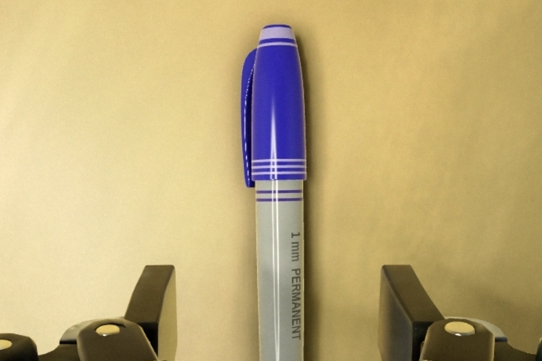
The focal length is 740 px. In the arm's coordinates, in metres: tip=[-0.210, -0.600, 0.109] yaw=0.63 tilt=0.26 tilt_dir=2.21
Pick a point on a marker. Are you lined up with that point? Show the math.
Marker: pixel (287, 301)
Where the gripper would land: (270, 277)
Error right in the image ≈ 0.006 m
Error up in the image ≈ -0.008 m
Image right, in the arm's axes = (cos(yaw), sin(yaw)) = (cos(0.63), sin(0.63)) = (0.808, 0.589)
Image up, in the arm's axes = (-sin(yaw), cos(yaw)) = (-0.589, 0.808)
Move = error right × image right + error up × image up = 0.006 × (0.808, 0.589) + (-0.008) × (-0.589, 0.808) = (0.010, -0.003) m
New position = tip + move = (-0.210, -0.600) + (0.010, -0.003) = (-0.200, -0.603) m
Distance to move = √(0.010² + (-0.003)²) = 0.010 m
Lined up (within 0.02 m)? 0.010 < 0.02, so yes
